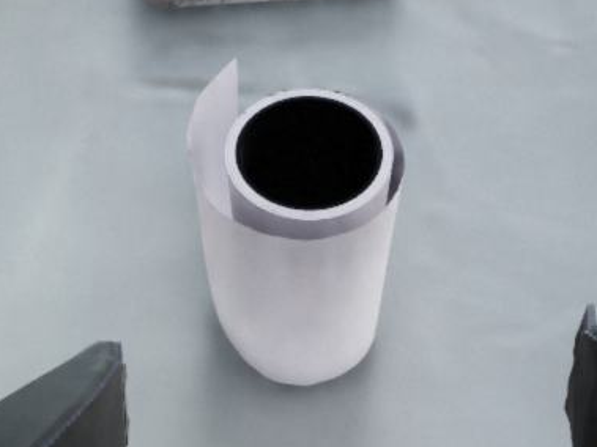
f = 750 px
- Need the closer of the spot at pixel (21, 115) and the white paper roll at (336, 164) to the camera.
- The white paper roll at (336, 164)
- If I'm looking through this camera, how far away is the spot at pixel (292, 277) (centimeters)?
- ~12.2 cm
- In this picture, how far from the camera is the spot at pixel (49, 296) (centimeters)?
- ~17.2 cm
